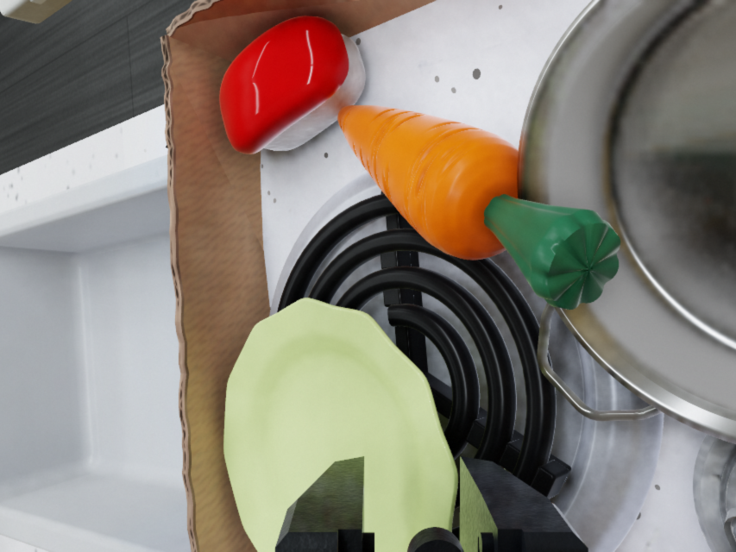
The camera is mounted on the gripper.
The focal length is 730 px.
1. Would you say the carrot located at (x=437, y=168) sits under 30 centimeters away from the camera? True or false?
True.
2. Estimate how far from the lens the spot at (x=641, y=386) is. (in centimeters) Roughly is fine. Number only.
15
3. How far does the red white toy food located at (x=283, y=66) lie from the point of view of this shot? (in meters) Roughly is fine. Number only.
0.22
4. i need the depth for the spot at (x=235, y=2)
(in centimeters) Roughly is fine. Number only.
22
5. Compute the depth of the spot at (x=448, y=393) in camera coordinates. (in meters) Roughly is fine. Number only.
0.21
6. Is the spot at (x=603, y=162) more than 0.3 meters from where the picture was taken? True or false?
False.
